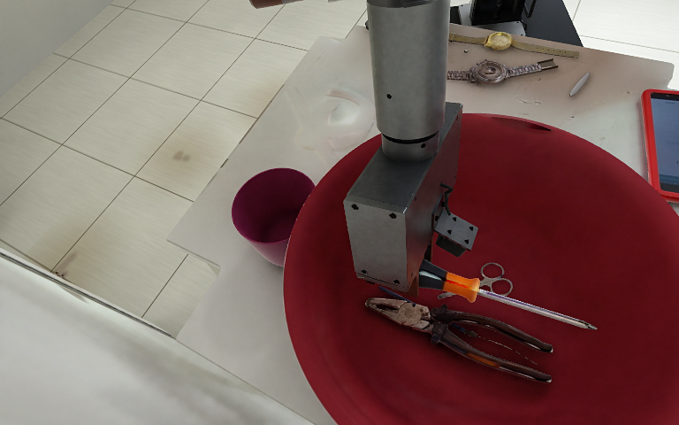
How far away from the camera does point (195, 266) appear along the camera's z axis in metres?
1.361

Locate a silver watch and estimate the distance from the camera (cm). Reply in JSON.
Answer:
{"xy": [496, 71], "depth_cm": 63.0}

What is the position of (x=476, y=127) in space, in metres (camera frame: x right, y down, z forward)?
(0.149, -0.092, 0.429)

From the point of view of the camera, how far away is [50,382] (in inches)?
8.00

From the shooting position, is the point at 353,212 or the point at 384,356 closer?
the point at 353,212

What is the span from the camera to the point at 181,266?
1368 millimetres

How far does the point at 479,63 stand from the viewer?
63.5cm

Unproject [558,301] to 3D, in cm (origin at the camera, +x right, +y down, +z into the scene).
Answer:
(24.0, 9.7, 43.2)

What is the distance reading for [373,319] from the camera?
1.500 feet

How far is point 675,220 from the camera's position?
34.1 centimetres

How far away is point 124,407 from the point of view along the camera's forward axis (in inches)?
9.11

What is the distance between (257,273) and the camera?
512mm

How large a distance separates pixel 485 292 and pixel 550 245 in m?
0.134

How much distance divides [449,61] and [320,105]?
230mm

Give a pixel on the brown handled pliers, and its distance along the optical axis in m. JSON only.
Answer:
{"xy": [437, 329], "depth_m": 0.421}

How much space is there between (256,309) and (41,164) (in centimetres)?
174.9

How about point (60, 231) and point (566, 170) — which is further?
point (60, 231)

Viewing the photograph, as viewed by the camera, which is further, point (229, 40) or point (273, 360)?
point (229, 40)

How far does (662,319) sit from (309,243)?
1.015 ft

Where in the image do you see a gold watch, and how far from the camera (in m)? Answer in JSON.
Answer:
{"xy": [498, 39], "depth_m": 0.665}
